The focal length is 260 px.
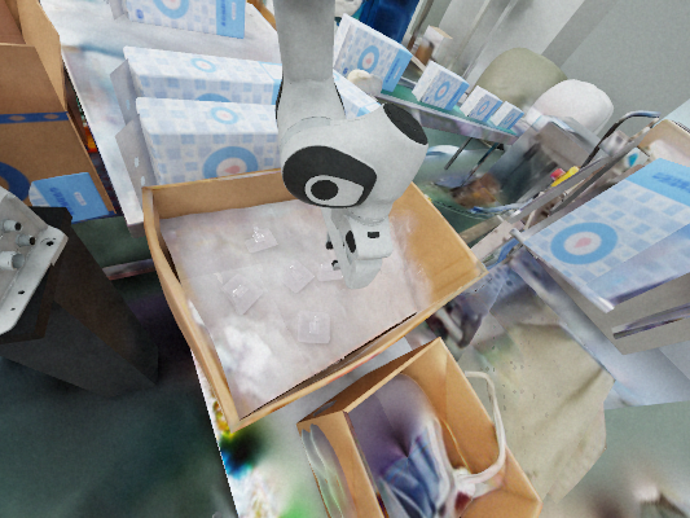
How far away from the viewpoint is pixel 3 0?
565 mm

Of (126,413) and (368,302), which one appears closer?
(368,302)

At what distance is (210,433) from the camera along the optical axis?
3.158 ft

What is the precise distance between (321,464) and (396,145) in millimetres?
614

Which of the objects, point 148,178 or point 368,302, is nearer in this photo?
point 148,178

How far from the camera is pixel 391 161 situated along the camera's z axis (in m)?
0.31

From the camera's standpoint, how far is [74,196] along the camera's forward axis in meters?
0.68

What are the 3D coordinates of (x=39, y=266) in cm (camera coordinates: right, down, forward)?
(-41.0, 0.8, 36.5)

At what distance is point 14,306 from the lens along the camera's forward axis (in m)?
0.33

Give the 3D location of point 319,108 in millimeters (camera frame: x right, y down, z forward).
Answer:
(-29, -179, 312)

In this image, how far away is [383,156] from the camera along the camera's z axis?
301mm

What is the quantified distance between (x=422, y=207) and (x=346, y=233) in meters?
0.34

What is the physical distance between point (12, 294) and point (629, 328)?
953 mm

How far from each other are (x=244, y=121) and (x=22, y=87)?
15.16 inches

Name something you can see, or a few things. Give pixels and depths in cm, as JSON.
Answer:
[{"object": "translucent plastic square", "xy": [312, 321], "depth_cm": 48.3}]

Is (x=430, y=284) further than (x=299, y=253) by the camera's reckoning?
Yes

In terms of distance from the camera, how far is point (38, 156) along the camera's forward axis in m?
0.57

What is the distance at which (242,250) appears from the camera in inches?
19.85
